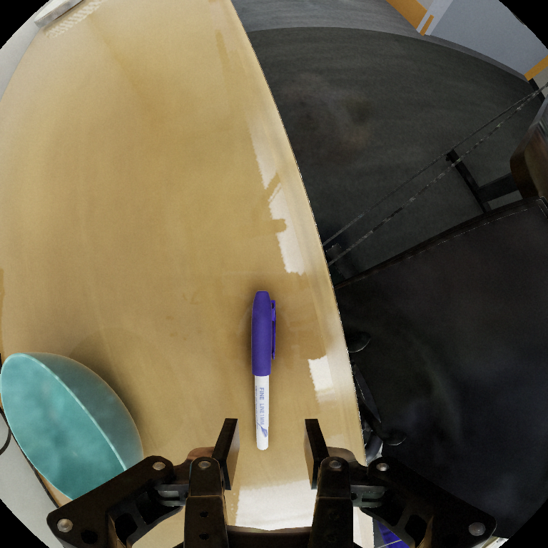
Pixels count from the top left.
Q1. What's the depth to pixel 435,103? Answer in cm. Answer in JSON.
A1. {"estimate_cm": 104.9}

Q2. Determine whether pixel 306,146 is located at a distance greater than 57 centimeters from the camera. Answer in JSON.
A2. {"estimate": true}

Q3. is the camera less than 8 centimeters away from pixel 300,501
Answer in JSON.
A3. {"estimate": false}

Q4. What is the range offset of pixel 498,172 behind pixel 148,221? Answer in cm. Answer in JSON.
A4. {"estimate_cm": 86.3}

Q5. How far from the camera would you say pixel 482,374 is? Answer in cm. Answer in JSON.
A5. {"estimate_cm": 15.0}

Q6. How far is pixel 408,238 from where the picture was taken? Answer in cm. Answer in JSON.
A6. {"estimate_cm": 101.1}

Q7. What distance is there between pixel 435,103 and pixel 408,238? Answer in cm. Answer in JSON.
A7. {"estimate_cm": 101.9}

